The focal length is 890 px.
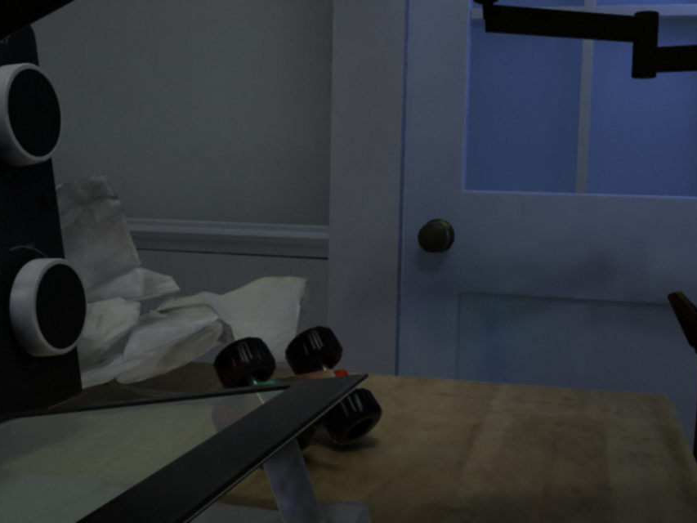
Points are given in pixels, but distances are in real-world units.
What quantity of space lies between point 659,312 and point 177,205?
34.95 inches

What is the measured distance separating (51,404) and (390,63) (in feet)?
3.931

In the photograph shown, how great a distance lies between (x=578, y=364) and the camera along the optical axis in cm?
152.0

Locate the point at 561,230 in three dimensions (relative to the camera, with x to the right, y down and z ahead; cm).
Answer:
(36.1, -5.2, 149.5)

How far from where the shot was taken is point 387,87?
1536 millimetres

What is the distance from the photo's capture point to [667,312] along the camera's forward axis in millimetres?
1474

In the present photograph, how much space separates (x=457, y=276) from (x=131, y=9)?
2.575 ft

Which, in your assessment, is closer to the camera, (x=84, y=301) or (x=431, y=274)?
(x=84, y=301)

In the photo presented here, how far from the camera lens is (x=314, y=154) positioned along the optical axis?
1.606 m

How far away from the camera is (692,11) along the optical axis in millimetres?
1414

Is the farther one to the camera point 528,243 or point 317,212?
point 317,212

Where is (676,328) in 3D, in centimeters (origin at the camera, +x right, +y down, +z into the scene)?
(54.9, 11.1, 147.2)

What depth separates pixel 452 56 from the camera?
4.978 ft

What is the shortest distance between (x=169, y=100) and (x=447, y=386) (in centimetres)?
123.8

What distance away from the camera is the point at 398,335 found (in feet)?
5.224

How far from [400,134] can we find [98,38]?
0.618 m

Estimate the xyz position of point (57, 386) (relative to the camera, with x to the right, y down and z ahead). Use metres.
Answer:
(-0.139, 0.060, 0.431)

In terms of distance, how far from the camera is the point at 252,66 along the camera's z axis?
1.621 meters

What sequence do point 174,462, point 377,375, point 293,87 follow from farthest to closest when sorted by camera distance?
point 293,87 > point 377,375 > point 174,462

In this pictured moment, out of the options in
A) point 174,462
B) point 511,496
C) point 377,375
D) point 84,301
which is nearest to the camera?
point 174,462

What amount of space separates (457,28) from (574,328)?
0.551m

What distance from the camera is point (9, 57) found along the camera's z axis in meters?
0.418

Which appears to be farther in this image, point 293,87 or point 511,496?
point 293,87
